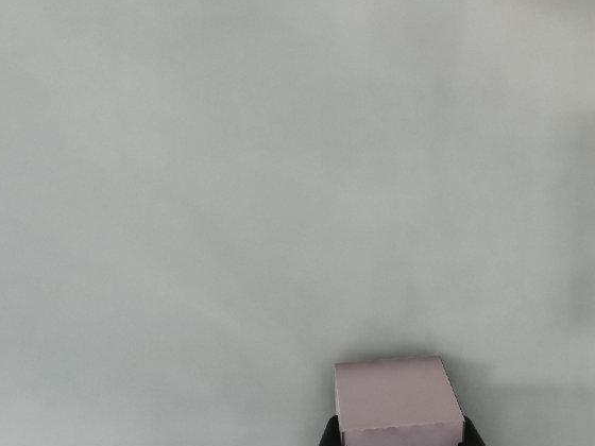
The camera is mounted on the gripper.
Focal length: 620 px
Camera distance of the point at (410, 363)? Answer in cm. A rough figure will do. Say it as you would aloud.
Twelve centimetres

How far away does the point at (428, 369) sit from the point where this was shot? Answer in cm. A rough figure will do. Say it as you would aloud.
Twelve centimetres

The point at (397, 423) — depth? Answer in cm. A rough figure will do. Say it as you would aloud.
Ten centimetres

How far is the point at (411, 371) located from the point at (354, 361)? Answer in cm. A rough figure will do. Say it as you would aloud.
One centimetre

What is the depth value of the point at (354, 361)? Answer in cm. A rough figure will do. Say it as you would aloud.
Twelve centimetres

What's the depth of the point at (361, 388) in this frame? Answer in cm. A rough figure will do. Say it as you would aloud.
Eleven centimetres

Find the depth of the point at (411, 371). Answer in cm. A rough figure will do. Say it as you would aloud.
Twelve centimetres

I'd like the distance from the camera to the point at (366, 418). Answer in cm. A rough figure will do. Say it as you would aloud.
Ten centimetres

